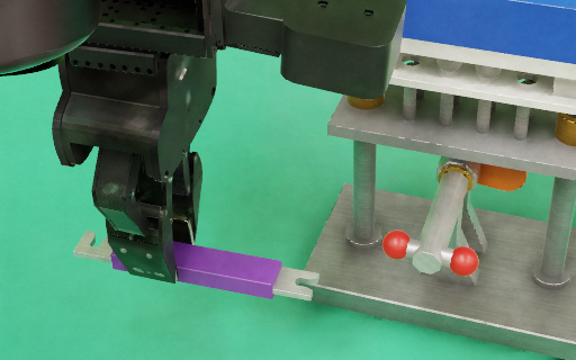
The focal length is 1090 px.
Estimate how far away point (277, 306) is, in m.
0.691
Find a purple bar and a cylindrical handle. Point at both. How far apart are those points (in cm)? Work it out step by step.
Purple bar: at (268, 272), depth ≈ 59.0 cm
Cylindrical handle: at (446, 198), depth ≈ 60.1 cm
Difference across the image ≈ 10.5 cm
Depth difference = 60.1 - 59.0 = 1.1 cm
Total distance = sqrt(difference across the image^2 + depth difference^2) = sqrt(10.5^2 + 1.1^2) = 10.6 cm
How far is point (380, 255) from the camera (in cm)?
69.6
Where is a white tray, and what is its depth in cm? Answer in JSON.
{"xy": [511, 91], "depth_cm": 57.1}
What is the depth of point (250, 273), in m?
0.589
